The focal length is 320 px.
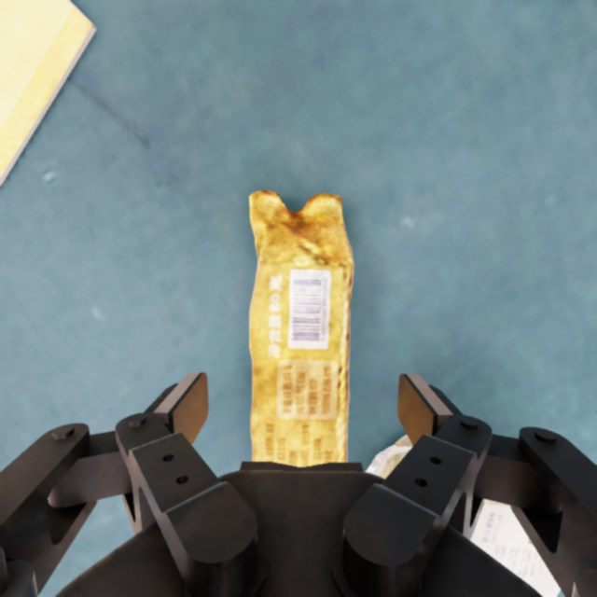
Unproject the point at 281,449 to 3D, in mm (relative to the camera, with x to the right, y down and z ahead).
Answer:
(-9, 76, 161)

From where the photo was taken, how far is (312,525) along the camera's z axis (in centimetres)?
6.3

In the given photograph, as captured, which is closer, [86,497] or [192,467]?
[192,467]

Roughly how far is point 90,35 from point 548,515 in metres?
0.29

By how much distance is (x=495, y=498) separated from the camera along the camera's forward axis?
0.300 ft

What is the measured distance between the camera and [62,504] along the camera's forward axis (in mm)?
90

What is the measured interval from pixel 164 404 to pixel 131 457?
0.03 m

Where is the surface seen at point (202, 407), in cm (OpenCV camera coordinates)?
(-4.1, 4.7, 13.7)

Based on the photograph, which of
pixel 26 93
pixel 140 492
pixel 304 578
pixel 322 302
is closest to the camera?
pixel 304 578

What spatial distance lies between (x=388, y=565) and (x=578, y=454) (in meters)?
0.07

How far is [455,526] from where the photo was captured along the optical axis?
3.03 inches

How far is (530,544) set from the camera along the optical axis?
0.16 m

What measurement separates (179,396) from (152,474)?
4.9 cm

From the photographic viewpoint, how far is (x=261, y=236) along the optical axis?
16.4cm

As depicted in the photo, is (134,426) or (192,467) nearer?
(192,467)

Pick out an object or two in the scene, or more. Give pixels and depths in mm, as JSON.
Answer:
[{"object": "gold wrapped snack packet", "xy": [281, 324], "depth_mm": 154}]

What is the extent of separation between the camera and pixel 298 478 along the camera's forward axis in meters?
0.08

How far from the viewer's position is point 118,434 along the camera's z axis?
9.2cm
